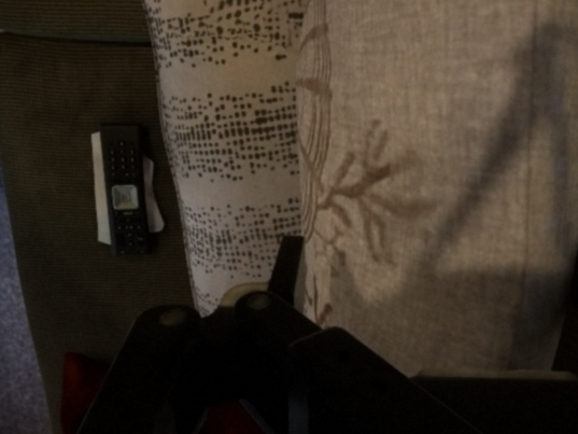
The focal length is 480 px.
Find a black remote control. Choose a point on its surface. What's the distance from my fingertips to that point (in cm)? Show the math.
Where the fingertips would meet: pixel (429, 246), depth ≈ 16.7 cm
Black remote control: pixel (124, 141), depth ≈ 65.9 cm
Forward = object depth - fingertip depth = 65.9 - 16.7 = 49.2 cm
Right of the fingertips ≈ -31.5 cm
Down from the fingertips ≈ -6.8 cm
Straight-line distance = sqrt(forward^2 + right^2 + down^2) = sqrt(49.2^2 + (-31.5)^2 + (-6.8)^2) = 58.8 cm
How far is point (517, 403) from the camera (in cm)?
8.4
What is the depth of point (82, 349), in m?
0.786
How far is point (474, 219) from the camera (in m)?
0.133
